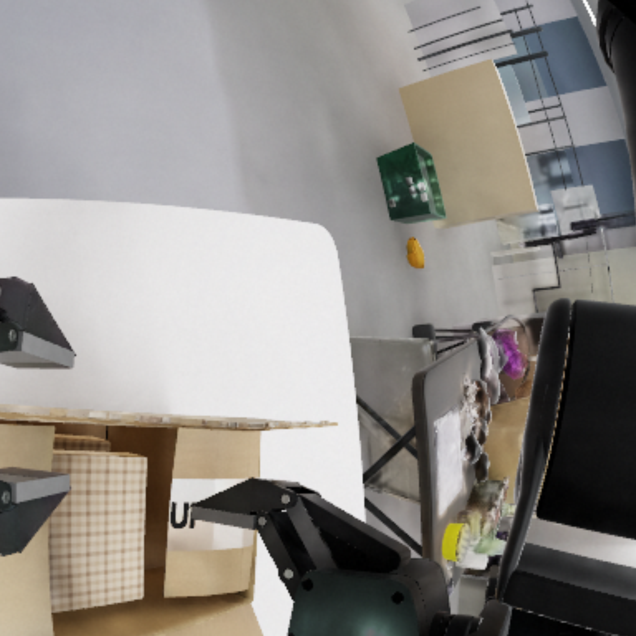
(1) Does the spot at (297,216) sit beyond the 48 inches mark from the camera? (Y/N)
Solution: Y
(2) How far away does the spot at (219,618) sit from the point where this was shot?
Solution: approx. 10.2 inches
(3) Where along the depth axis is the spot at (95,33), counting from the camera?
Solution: approx. 47.5 inches
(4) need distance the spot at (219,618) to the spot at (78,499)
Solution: approx. 5.2 inches
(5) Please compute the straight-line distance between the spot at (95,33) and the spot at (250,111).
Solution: approx. 31.0 inches
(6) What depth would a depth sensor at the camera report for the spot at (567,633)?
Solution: approx. 5.6 inches
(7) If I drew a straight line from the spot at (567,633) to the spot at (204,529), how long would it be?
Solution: approx. 9.2 inches
